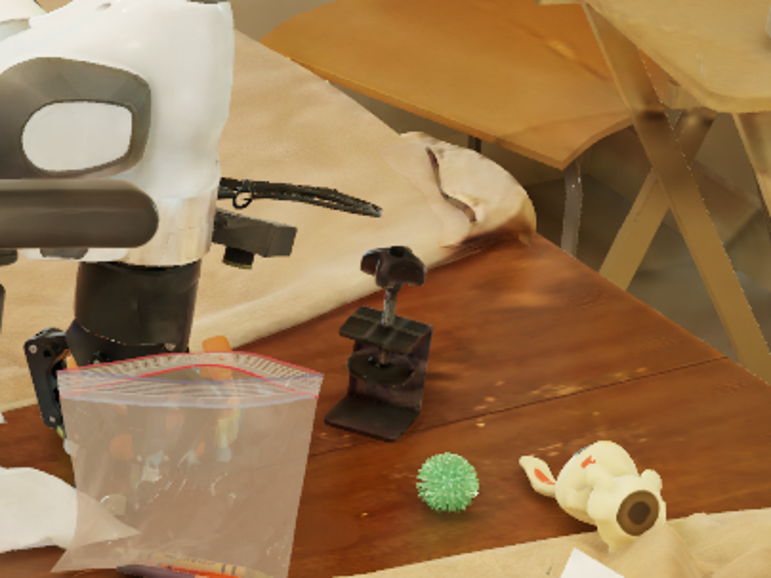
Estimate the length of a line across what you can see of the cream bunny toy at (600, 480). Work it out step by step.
True size ≈ 5.4 cm
Edges: (572, 514), (625, 451)
Size in the image = √((625 - 572)² + (514 - 451)²) = 82 px
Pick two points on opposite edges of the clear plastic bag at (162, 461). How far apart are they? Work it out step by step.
True size ≈ 14.3 cm
Edges: (70, 459), (305, 466)
Size in the image = √((305 - 70)² + (466 - 459)²) = 235 px
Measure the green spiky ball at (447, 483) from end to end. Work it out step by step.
True size ≈ 4.0 cm
Edges: (421, 501), (472, 467)
Size in the image = √((472 - 421)² + (501 - 467)²) = 61 px
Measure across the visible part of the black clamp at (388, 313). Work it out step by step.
True size ≈ 13.2 cm
Edges: (369, 436), (399, 246)
Size in the image = √((399 - 369)² + (436 - 246)²) = 192 px
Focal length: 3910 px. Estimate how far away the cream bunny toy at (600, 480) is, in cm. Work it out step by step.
Depth = focal length · true size / size in the image = 3910 · 5.4 / 82 = 257.5 cm
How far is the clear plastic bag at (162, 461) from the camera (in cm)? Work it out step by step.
Depth = focal length · true size / size in the image = 3910 · 14.3 / 235 = 237.9 cm
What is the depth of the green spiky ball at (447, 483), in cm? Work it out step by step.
Depth = focal length · true size / size in the image = 3910 · 4.0 / 61 = 256.4 cm
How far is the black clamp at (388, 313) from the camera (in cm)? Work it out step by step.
Depth = focal length · true size / size in the image = 3910 · 13.2 / 192 = 268.8 cm
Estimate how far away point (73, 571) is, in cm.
241.6
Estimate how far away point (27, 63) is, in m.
2.299
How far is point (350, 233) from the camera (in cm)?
289.3
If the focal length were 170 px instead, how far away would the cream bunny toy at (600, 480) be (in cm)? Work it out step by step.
Depth = focal length · true size / size in the image = 170 · 5.4 / 82 = 11.2 cm
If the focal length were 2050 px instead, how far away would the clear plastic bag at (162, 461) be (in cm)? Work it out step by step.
Depth = focal length · true size / size in the image = 2050 · 14.3 / 235 = 124.7 cm
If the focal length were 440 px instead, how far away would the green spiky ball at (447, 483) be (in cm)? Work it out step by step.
Depth = focal length · true size / size in the image = 440 · 4.0 / 61 = 28.9 cm
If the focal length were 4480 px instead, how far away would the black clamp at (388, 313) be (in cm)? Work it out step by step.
Depth = focal length · true size / size in the image = 4480 · 13.2 / 192 = 308.0 cm
